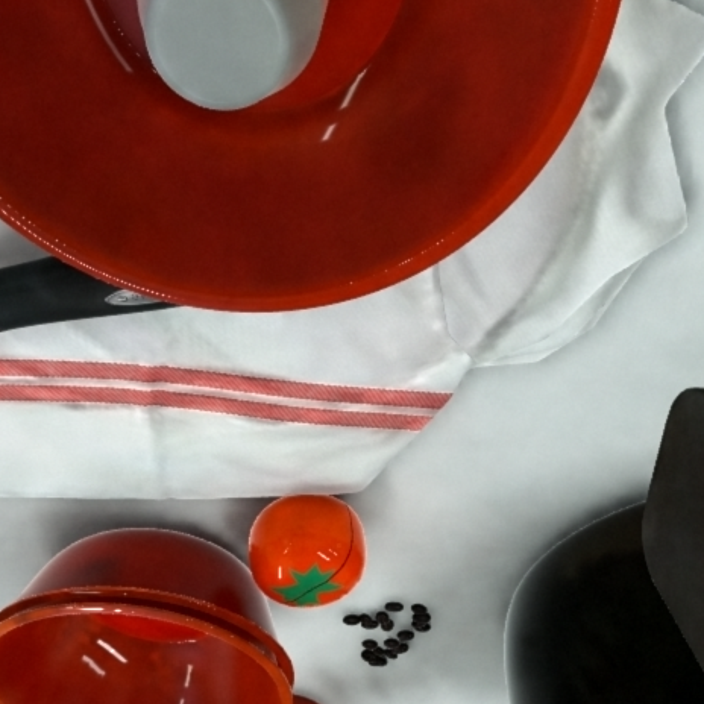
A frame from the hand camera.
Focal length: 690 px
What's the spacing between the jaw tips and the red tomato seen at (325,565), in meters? about 0.268 m
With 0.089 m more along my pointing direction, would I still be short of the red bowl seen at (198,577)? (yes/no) yes
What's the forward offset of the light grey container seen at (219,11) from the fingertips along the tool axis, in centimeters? about 7.6 cm
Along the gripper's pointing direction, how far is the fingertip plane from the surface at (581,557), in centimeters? about 20.3 cm
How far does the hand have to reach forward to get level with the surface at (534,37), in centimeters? about 11.3 cm
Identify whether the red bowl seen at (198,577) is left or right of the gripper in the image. left
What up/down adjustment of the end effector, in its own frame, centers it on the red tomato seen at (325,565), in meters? 0.195 m down
